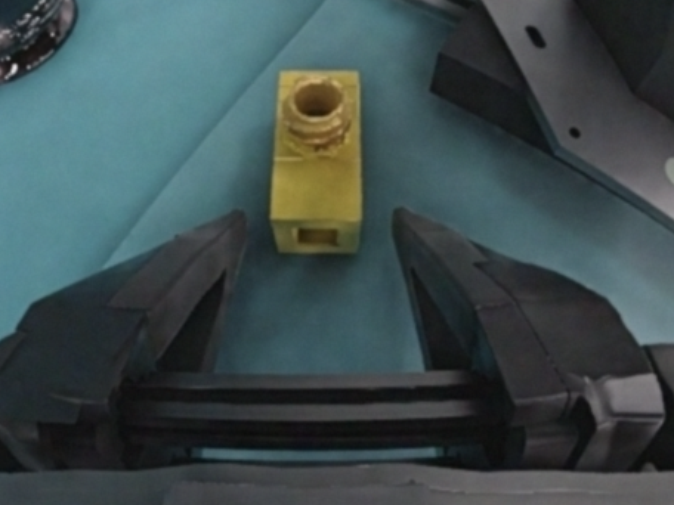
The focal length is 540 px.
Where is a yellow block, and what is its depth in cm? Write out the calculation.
Position in the image: (306, 197)
Edges: (316, 71), (316, 252)
Size in the image = 252 − 71 = 181 px
Physical size ≈ 5.6 cm
Depth = focal length × physical size / size in the image = 540 × 5.6 / 181 = 16.7 cm
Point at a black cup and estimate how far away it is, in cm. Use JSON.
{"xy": [5, 5], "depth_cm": 17.3}
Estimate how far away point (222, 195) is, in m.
0.185
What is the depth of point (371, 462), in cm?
10.9
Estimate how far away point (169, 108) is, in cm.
20.0
